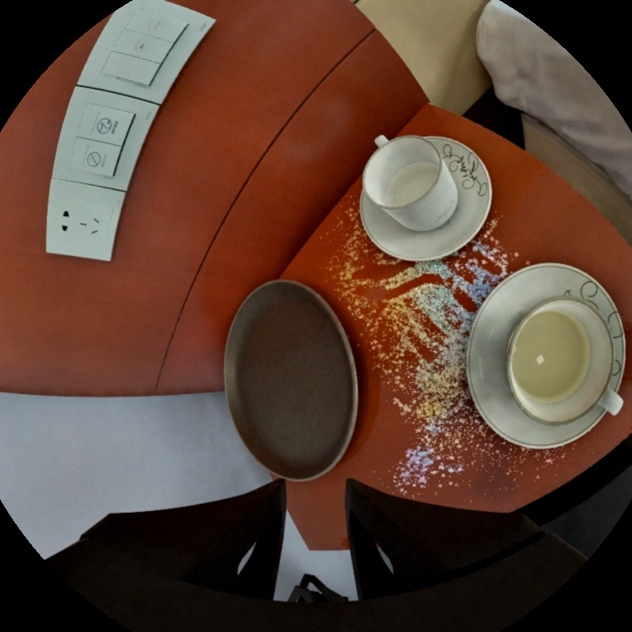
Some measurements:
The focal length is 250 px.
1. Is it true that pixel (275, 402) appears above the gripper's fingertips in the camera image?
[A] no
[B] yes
[B]
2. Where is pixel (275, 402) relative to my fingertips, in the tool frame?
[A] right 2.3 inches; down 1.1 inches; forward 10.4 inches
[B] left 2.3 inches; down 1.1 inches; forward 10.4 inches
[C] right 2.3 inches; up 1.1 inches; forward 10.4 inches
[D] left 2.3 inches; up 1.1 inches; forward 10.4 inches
[B]
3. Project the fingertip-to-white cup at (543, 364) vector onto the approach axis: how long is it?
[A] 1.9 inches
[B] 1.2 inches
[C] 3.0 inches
[B]
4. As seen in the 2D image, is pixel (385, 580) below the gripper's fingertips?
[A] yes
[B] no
[A]
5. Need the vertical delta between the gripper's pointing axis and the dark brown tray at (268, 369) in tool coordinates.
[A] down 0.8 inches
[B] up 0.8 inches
[B]
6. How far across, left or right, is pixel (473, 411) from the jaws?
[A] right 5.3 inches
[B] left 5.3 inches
[A]
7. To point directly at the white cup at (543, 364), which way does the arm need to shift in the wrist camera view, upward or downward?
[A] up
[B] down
[A]
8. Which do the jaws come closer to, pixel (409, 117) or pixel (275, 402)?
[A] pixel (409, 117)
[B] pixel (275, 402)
[B]
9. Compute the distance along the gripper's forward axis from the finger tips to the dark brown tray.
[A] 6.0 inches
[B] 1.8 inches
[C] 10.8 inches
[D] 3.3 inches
[C]
